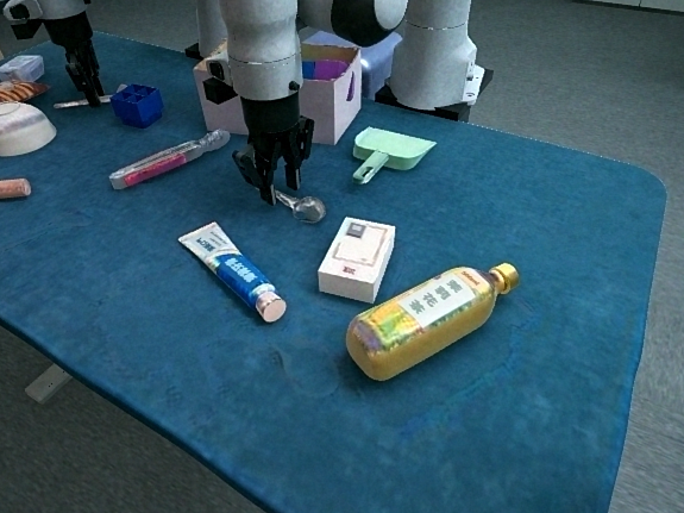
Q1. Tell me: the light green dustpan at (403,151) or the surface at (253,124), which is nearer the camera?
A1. The surface at (253,124)

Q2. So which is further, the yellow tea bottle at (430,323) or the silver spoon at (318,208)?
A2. The silver spoon

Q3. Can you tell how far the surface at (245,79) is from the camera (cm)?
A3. 58.2 cm

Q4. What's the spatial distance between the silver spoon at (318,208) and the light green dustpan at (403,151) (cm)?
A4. 21.2 cm

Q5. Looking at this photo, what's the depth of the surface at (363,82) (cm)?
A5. 108.1 cm

